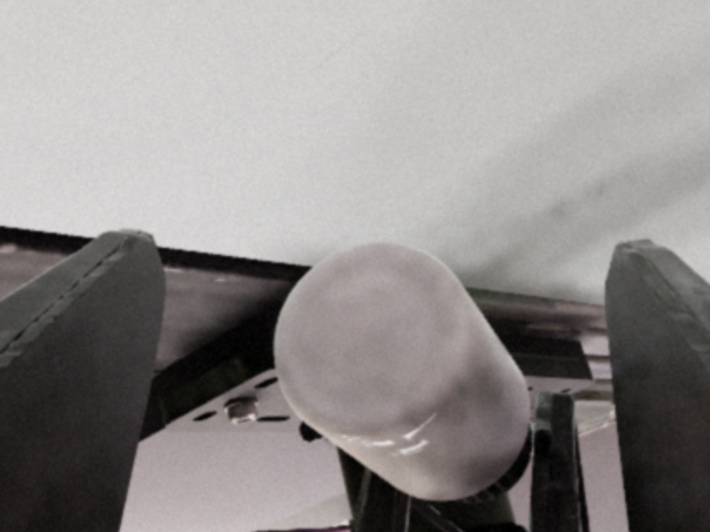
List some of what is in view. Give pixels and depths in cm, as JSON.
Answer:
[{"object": "small white oil bottle", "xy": [363, 368], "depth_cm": 11.1}]

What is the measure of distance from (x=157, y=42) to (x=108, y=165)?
0.178 ft

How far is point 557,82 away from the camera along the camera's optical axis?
1.041 ft

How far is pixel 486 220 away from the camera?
39.8 cm

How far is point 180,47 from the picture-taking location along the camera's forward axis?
0.26 meters

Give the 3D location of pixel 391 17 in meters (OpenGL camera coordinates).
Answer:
(0.008, 0.056, -0.269)

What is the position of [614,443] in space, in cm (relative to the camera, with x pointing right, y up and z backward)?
(16.9, -11.5, -76.8)

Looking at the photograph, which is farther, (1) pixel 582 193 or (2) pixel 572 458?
(1) pixel 582 193

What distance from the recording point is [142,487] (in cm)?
53.1

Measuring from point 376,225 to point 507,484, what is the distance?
24.0 centimetres

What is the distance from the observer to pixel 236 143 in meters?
0.31

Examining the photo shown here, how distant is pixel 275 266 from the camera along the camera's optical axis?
393 mm

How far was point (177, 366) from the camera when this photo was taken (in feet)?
1.47

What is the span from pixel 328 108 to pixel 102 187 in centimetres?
6.3

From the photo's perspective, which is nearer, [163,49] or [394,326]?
[394,326]

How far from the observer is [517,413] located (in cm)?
12.7

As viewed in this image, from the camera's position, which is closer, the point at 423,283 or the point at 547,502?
the point at 423,283

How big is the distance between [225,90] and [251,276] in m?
0.11
